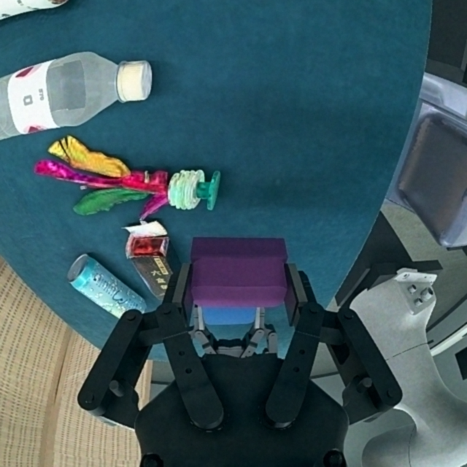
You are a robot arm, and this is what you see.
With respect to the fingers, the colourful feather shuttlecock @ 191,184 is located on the left.
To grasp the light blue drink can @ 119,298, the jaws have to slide left.
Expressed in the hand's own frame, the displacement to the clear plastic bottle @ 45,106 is 0.146 m left, 0.125 m up and 0.033 m forward.
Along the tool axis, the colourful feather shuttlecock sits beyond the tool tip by 0.089 m.
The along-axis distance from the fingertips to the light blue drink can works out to 0.120 m.
